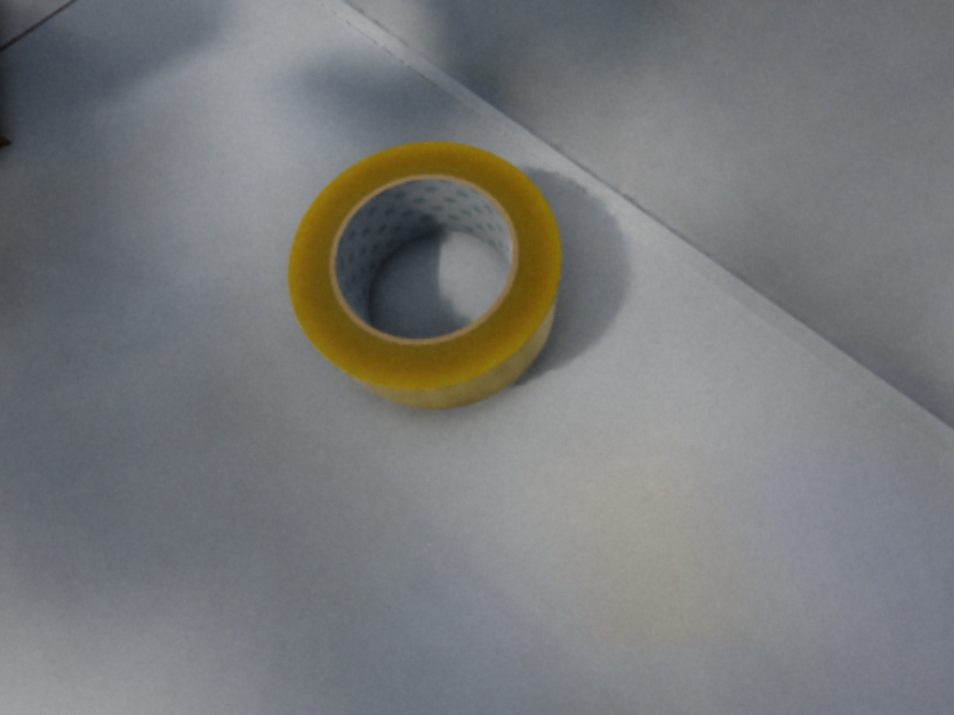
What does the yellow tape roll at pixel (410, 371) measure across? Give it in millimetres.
I'd say 123 millimeters.
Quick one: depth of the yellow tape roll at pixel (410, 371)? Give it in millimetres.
The depth is 190 millimeters.
